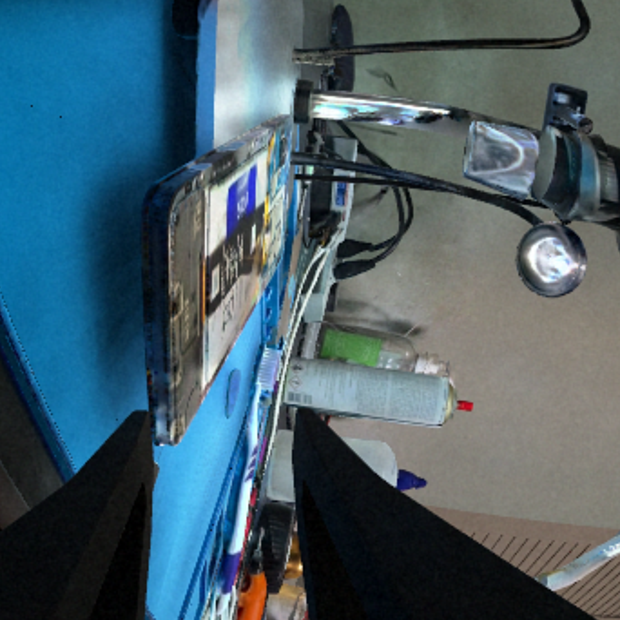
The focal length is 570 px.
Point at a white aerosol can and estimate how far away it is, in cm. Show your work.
Location: (397, 390)
Endpoints: (374, 420), (381, 368)
Apparent span = √((381 - 374)² + (420 - 368)²) = 52 px
Real span ≈ 5.1 cm
Depth = focal length × real span / apparent span = 570 × 5.1 / 52 = 55.9 cm
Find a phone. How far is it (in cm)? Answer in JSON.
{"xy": [189, 269], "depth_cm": 14.1}
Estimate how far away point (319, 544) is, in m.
0.10
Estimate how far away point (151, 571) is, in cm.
23.0
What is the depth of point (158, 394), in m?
0.15
